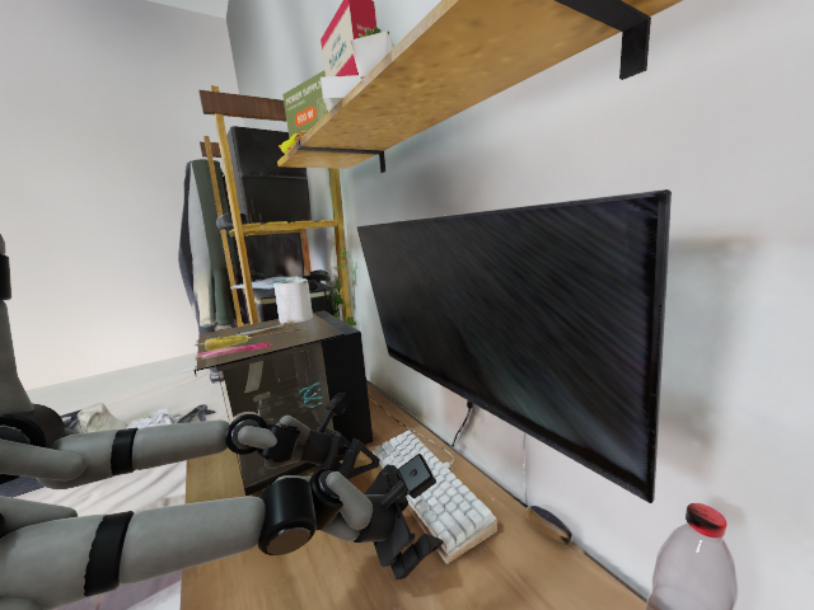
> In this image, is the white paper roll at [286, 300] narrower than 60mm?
No.
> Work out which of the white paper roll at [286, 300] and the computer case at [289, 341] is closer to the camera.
computer case
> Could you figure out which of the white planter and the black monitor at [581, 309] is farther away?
white planter
